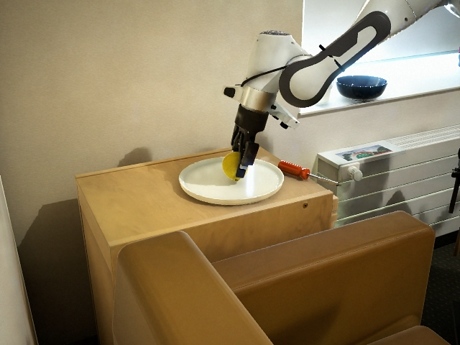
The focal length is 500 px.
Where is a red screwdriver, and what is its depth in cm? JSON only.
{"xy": [297, 169], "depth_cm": 128.3}
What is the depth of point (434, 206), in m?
1.993
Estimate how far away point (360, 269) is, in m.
1.062
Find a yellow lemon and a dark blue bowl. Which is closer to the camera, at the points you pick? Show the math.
Yellow lemon: pixel (230, 169), depth ~ 121.4 cm
Dark blue bowl: pixel (353, 83), depth ~ 189.0 cm
Depths: 121.4 < 189.0
Closer: yellow lemon
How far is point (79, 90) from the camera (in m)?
1.343
